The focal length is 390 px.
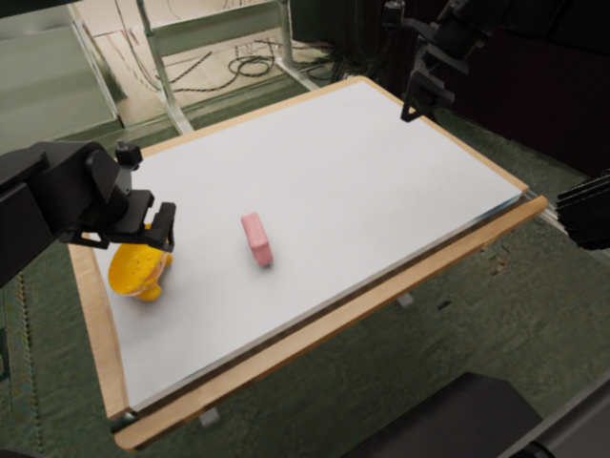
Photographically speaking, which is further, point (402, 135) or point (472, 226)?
point (402, 135)

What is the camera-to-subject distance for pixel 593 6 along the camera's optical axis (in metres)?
0.450

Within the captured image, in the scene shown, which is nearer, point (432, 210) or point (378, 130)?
point (432, 210)

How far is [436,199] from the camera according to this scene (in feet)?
2.334

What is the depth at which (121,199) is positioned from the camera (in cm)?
48.0

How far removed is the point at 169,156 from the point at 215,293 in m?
0.376

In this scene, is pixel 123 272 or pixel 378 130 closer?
pixel 123 272

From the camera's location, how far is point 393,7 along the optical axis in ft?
1.705

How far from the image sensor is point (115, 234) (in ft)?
1.588

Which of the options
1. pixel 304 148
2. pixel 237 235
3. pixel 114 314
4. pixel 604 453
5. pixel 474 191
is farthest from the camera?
pixel 304 148

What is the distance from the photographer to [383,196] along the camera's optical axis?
2.372 feet

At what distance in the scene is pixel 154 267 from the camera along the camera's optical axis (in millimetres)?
562

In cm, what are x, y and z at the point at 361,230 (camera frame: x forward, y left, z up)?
(66.9, -9.7, -0.2)

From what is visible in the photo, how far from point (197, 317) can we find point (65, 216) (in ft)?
0.808

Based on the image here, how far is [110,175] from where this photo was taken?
44.0 cm

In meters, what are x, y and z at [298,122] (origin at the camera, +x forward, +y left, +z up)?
(0.893, 0.014, 0.244)

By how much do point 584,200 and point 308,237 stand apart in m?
0.505

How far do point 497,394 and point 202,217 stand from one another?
2.350 feet

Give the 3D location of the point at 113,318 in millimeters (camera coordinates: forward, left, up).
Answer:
(574, 282, -131)

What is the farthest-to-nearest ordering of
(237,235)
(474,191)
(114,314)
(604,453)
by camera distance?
(474,191) → (237,235) → (114,314) → (604,453)

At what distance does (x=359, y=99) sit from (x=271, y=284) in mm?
561

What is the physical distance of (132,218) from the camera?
1.599 ft

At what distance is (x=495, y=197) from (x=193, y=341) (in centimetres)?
57.0
